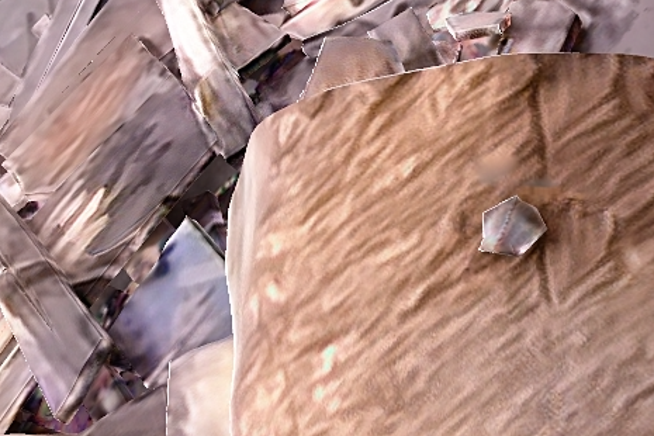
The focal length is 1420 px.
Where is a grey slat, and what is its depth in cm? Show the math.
Position in the image: (52, 335)
Endpoints: (2, 311), (64, 273)
Apparent size = √((64 - 2)² + (311 - 273)²) = 73 px
Real size ≈ 3.4 cm
Depth = focal length · real size / apparent size = 1420 · 3.4 / 73 = 66.1 cm
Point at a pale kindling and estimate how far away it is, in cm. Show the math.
Position in the image: (211, 93)
Endpoints: (182, 81), (226, 59)
Apparent size = √((226 - 182)² + (81 - 59)²) = 49 px
Real size ≈ 2.6 cm
Depth = focal length · real size / apparent size = 1420 · 2.6 / 49 = 75.3 cm
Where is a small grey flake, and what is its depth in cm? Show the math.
Position in the image: (504, 224)
Endpoints: (479, 246), (538, 213)
Apparent size = √((538 - 479)² + (246 - 213)²) = 68 px
Real size ≈ 1.9 cm
Depth = focal length · real size / apparent size = 1420 · 1.9 / 68 = 39.7 cm
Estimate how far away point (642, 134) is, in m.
0.409
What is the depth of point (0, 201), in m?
0.729
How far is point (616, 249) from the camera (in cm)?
39.3
